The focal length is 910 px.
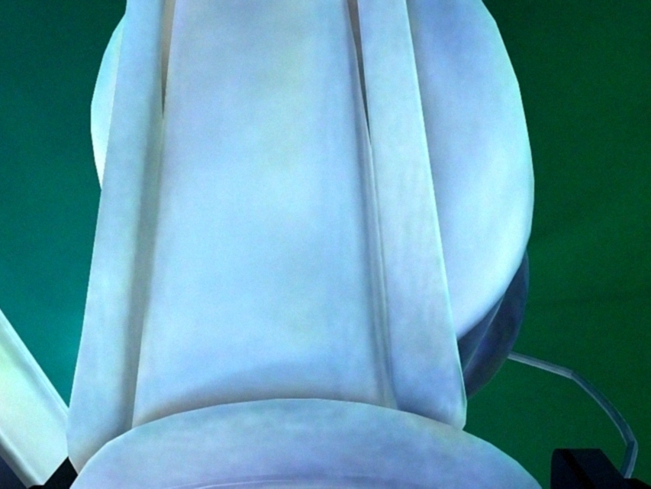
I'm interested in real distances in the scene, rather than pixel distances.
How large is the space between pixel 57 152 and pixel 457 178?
0.17m

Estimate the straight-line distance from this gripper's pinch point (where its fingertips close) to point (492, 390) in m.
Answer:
0.22

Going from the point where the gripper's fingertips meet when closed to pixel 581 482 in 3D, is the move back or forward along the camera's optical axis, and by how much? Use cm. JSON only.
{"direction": "back", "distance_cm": 1.9}

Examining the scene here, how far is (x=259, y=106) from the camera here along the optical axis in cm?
13.8

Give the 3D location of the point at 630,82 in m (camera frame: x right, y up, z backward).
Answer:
(0.088, 0.047, -0.264)

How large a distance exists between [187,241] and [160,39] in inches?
2.00

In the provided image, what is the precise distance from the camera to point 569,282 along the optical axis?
0.32m

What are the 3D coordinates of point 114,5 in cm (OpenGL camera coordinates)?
(-5.9, 6.7, -25.4)

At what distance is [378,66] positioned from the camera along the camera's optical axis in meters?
0.14

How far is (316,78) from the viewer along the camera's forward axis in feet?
0.45

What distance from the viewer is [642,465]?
0.39 m

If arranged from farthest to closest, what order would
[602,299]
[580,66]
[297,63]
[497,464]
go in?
[602,299]
[580,66]
[297,63]
[497,464]

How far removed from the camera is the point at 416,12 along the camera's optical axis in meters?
0.15

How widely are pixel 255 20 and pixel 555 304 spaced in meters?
0.21

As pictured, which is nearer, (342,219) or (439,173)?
(342,219)

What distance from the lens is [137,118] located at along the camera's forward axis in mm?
146

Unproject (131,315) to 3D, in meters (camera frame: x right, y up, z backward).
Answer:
(-0.027, -0.010, -0.125)

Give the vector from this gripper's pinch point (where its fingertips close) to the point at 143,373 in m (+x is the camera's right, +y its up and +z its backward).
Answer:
(-0.024, 0.027, 0.034)

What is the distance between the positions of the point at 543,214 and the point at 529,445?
13.0 cm

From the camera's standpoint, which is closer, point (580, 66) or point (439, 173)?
point (439, 173)

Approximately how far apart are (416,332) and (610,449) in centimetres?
30.7

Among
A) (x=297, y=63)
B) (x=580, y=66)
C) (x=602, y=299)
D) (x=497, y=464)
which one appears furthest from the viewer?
(x=602, y=299)

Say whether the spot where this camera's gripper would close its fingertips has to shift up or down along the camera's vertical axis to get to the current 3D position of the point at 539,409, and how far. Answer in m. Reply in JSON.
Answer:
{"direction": "down", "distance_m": 0.024}

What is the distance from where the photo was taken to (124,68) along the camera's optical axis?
6.04 inches

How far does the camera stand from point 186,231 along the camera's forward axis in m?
0.13

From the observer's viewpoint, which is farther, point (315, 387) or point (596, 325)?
point (596, 325)
